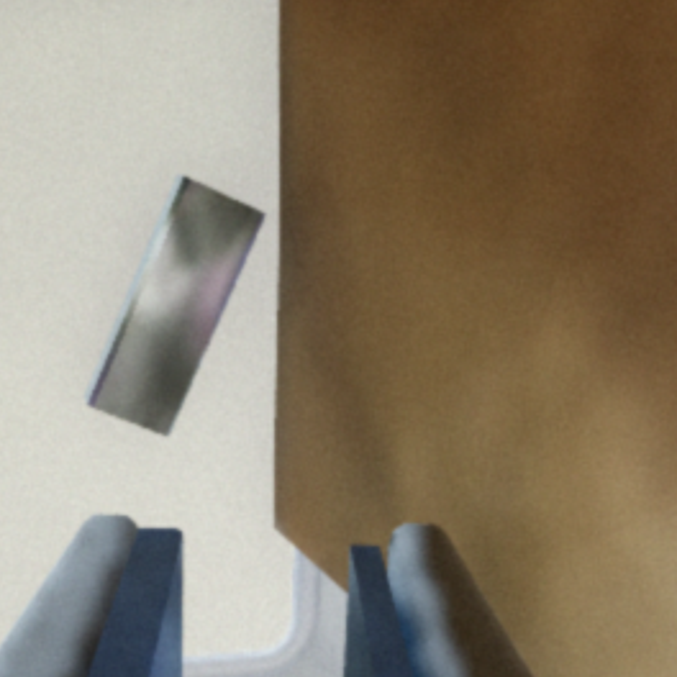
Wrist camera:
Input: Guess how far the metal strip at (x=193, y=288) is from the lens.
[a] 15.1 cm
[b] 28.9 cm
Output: [a] 15.1 cm
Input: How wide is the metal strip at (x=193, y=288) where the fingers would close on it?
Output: 1.3 cm.
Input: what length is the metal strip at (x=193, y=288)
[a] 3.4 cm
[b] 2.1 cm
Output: [a] 3.4 cm
